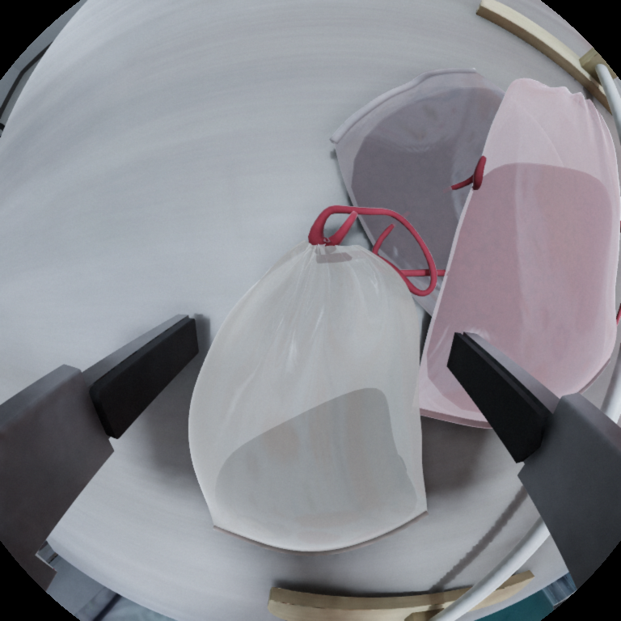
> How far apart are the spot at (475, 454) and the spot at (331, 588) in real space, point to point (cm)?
12.1cm
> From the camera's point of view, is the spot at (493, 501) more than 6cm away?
Yes
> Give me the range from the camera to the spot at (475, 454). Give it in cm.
9.0cm
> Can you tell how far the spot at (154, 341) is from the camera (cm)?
6.0cm
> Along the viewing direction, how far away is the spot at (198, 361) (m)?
0.094m
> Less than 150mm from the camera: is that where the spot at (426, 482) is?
Yes
